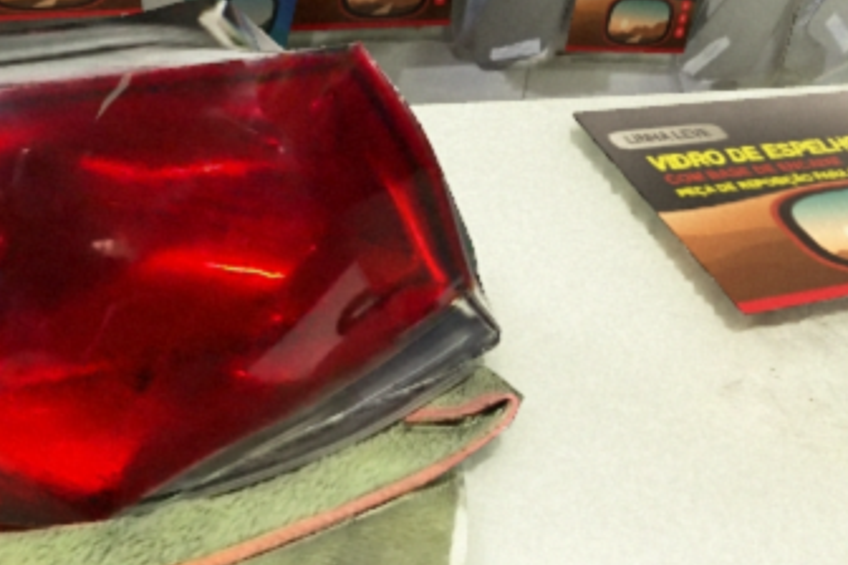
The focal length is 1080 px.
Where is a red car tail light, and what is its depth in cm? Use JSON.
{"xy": [51, 258], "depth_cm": 31.2}
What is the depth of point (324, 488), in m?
0.384
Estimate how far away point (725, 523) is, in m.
0.423
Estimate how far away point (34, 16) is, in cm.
132.6
